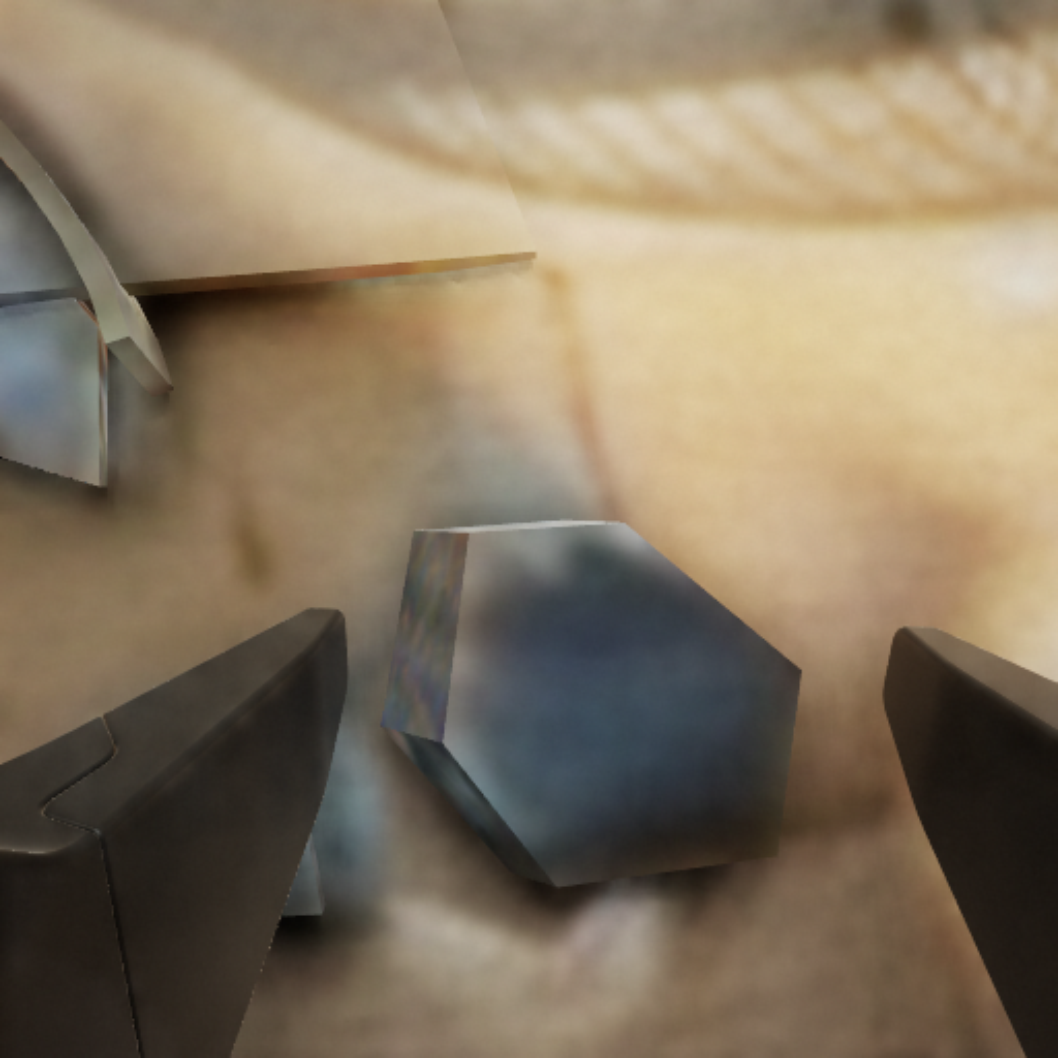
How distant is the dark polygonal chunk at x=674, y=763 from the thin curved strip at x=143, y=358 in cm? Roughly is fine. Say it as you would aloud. eight centimetres
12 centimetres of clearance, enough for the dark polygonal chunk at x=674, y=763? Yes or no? yes
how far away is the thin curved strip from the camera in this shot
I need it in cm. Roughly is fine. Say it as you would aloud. twelve centimetres
